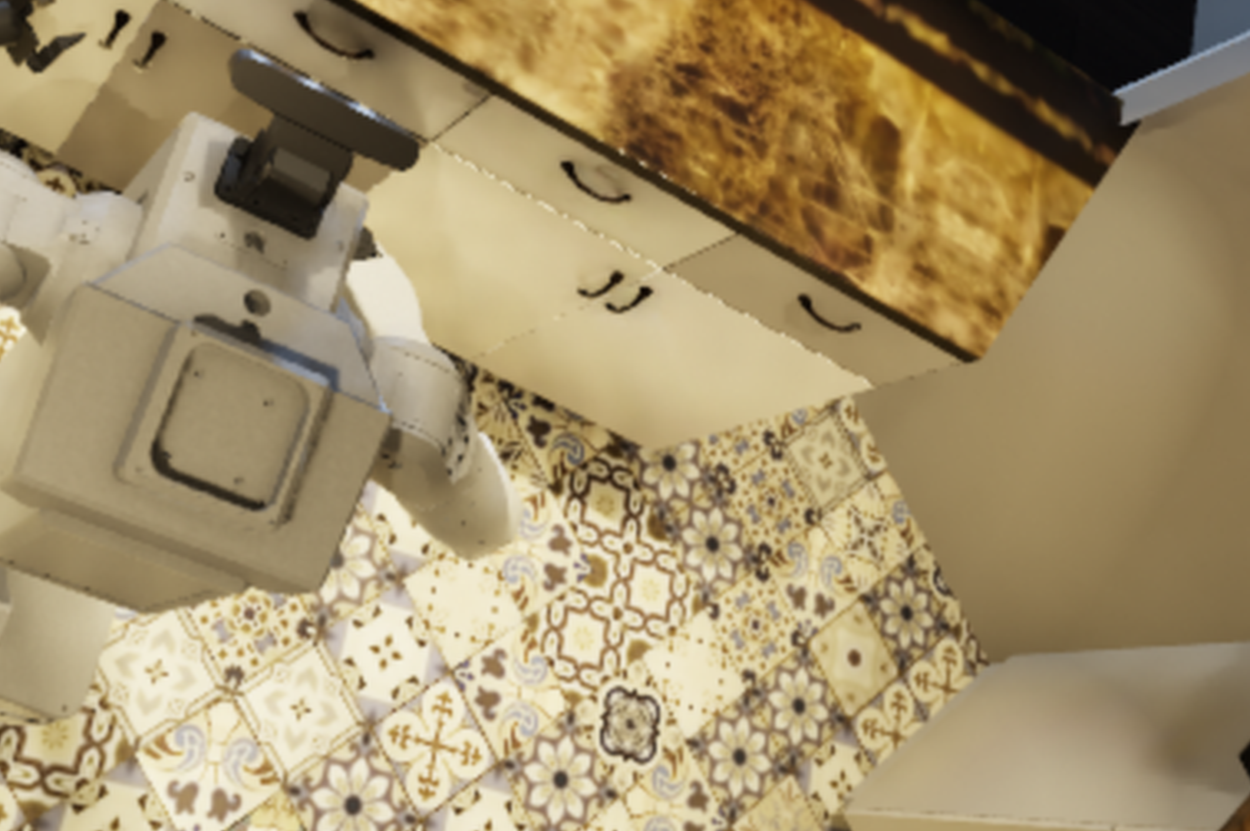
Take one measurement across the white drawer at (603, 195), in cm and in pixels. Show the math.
True size ≈ 44.1 cm
Edges: (462, 118), (703, 250)
Size in pixels = sqrt((703 - 462)^2 + (250 - 118)^2) = 275 px
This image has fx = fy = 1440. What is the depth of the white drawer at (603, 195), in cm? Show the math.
Distance = focal length * true size / size in pixels = 1440 * 44.1 / 275 = 230.9 cm
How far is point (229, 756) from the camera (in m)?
2.601
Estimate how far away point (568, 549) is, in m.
3.029
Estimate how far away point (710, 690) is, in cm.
310.8
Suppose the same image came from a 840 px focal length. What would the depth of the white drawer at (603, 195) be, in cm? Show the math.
Distance = focal length * true size / size in pixels = 840 * 44.1 / 275 = 134.7 cm
